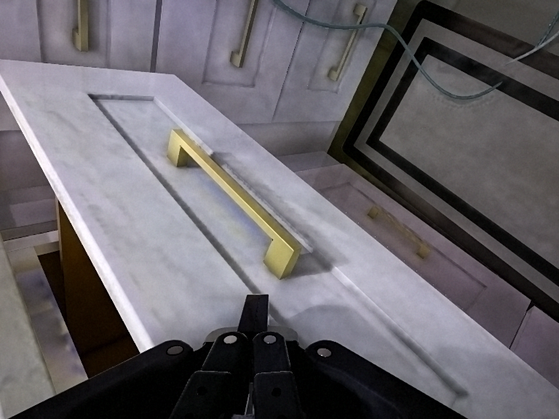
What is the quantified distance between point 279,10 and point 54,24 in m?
0.33

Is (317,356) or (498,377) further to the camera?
(498,377)

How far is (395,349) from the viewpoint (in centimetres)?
18.9

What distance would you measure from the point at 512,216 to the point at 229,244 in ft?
2.61

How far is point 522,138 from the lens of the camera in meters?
0.72

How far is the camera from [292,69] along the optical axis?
0.66 meters

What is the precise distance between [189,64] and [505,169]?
2.355ft

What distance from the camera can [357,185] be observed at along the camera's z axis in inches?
32.86

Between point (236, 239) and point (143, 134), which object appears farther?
point (143, 134)

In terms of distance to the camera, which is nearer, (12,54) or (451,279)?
(12,54)

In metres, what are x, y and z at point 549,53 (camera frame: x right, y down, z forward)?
(0.550, -0.319, 0.668)

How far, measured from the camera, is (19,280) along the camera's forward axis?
39.0cm

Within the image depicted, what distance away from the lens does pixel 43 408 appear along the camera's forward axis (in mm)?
84

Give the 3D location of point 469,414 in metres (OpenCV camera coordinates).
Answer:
(0.096, 0.103, 0.165)

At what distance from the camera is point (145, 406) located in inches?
4.24

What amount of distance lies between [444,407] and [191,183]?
0.22m

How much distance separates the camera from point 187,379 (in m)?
0.10
